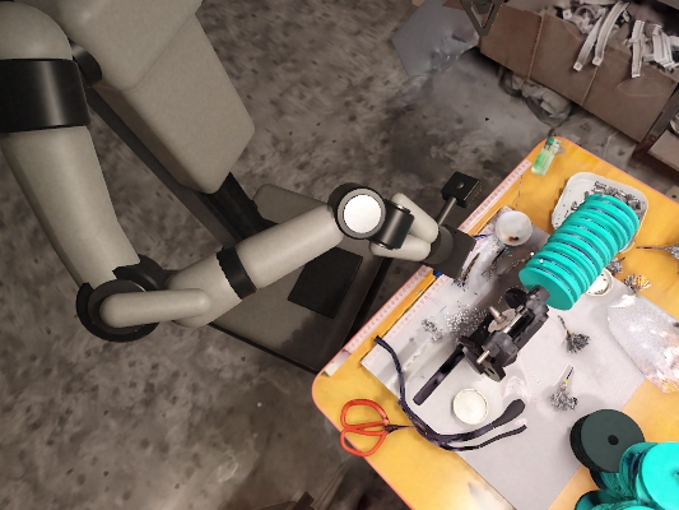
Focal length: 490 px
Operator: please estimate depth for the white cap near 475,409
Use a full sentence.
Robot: As far as I can tell, the white cap near 475,409 is 73.2 cm from the camera.
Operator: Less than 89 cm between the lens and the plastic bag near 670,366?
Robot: Yes
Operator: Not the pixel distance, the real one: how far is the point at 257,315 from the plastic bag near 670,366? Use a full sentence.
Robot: The distance separating the point at 257,315 and the plastic bag near 670,366 is roughly 98.5 cm.
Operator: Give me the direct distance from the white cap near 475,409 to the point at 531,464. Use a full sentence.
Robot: The distance separating the white cap near 475,409 and the point at 531,464 is roughly 10.5 cm.
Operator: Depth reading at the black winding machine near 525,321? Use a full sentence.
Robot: Seen from the camera, the black winding machine near 525,321 lies at a depth of 61.0 cm.
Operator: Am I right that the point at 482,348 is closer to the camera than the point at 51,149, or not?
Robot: No
